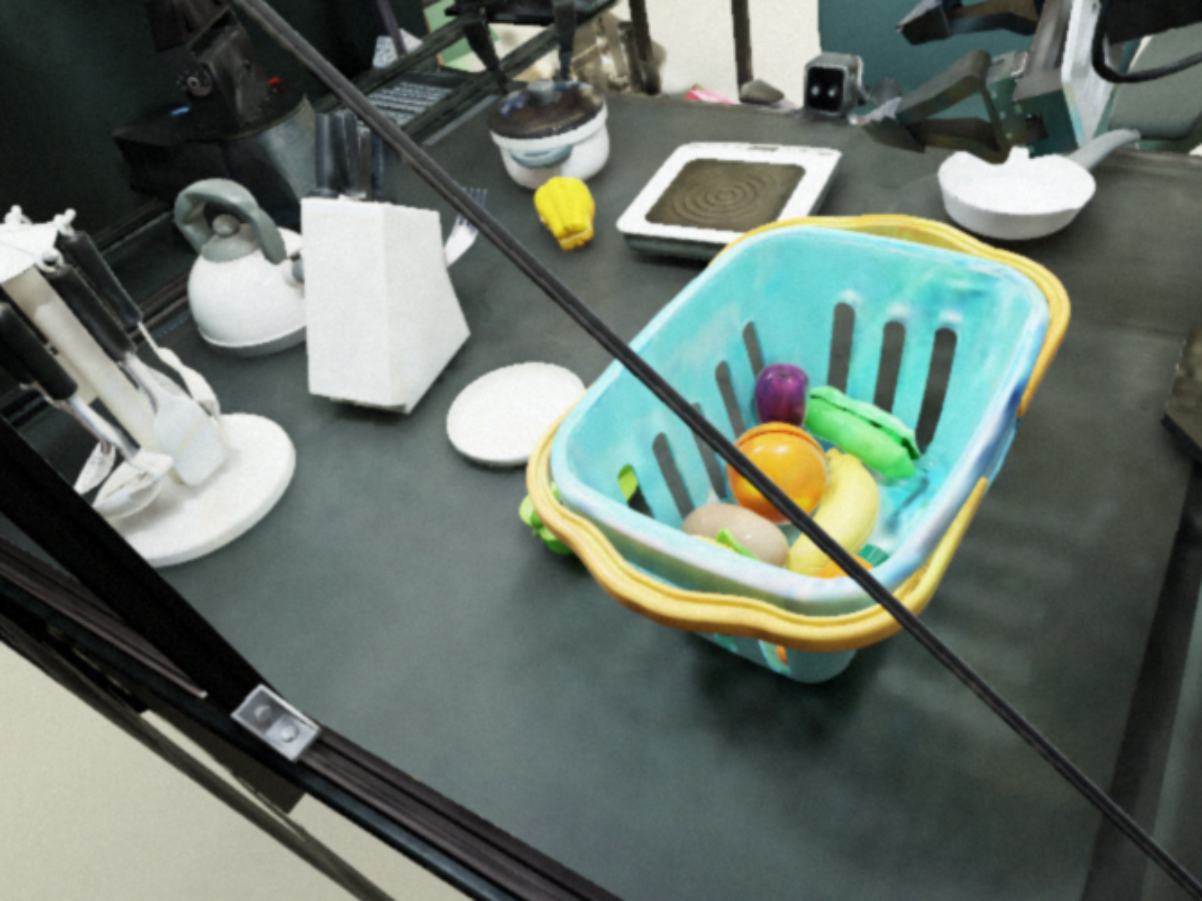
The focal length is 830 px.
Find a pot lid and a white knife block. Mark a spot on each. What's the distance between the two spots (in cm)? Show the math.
Pot lid: at (518, 119), depth ≈ 77.7 cm
White knife block: at (359, 276), depth ≈ 56.7 cm
Gap across the image ≈ 21.2 cm
Depth gap = 77.7 - 56.7 = 21.0 cm
Total distance = √(gap across the image² + depth gap²) = √(21.2² + 21.0²) = 29.8 cm
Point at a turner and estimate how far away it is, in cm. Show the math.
Position in the image: (181, 424)
Edge pixels: (73, 266), (211, 471)
Apparent size = √((211 - 73)² + (471 - 266)²) = 247 px
True size ≈ 15.2 cm
Depth = focal length × true size / apparent size = 830 × 15.2 / 247 = 51.1 cm
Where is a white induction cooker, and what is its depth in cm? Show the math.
Position in the image: (748, 197)
Edge pixels: (636, 196), (819, 207)
Apparent size = √((819 - 636)² + (207 - 196)²) = 183 px
True size ≈ 15.8 cm
Depth = focal length × true size / apparent size = 830 × 15.8 / 183 = 71.7 cm
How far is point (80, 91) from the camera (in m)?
0.861
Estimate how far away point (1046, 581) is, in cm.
44.8
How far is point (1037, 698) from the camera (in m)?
0.404
